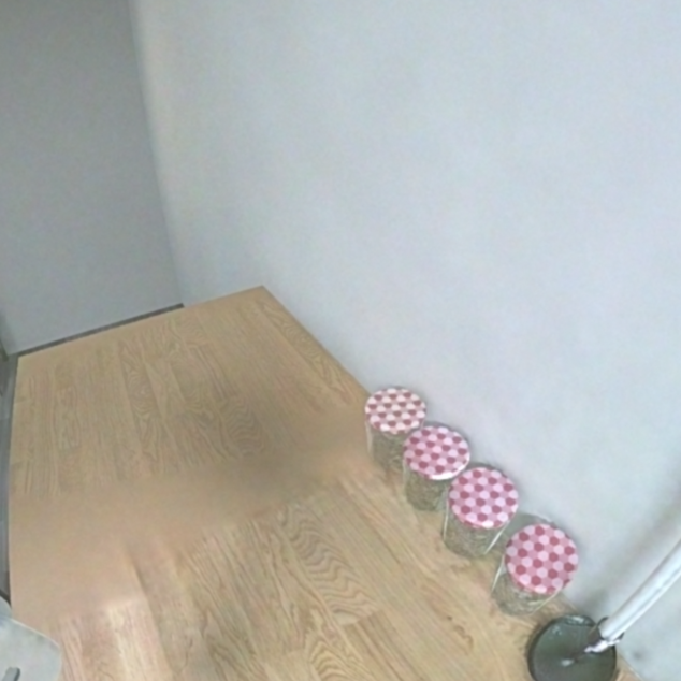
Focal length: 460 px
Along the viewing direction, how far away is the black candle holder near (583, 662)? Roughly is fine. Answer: 16 inches.
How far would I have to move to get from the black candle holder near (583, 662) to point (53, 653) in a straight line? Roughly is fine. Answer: 21 inches.
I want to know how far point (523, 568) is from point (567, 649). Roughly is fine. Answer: 5 inches.
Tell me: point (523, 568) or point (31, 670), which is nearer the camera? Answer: Point (31, 670).
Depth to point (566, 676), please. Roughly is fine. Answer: 15 inches.
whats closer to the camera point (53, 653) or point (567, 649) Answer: Point (53, 653).
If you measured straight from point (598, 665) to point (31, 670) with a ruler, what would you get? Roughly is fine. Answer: 22 inches.
